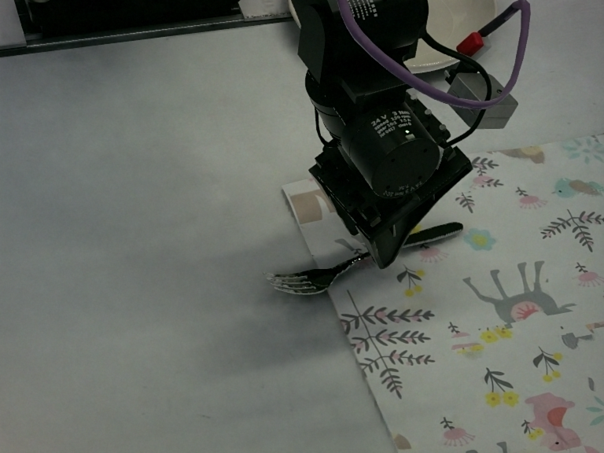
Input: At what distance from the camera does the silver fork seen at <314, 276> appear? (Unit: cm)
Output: roughly 157 cm
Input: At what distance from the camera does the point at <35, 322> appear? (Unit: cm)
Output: roughly 152 cm
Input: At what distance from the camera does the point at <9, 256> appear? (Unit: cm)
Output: roughly 157 cm
